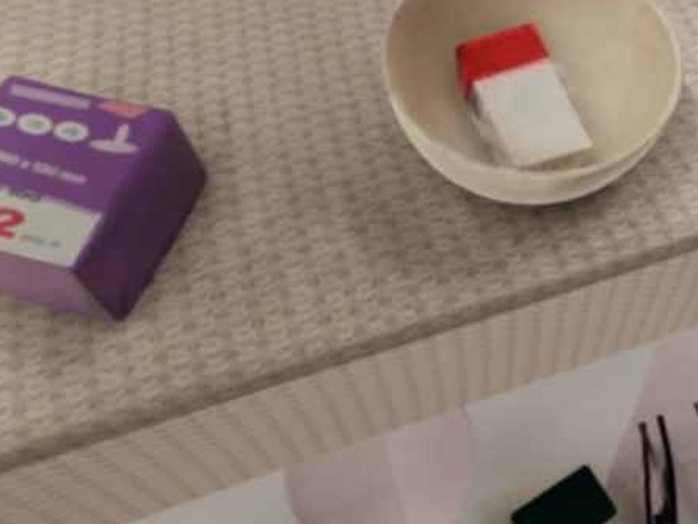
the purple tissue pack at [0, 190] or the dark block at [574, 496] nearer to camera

purple tissue pack

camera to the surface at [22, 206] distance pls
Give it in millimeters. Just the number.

264

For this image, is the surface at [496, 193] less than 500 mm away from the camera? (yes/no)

Yes

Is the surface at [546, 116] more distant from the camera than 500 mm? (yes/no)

No

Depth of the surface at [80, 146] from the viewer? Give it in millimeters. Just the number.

270

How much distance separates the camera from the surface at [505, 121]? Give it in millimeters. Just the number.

274

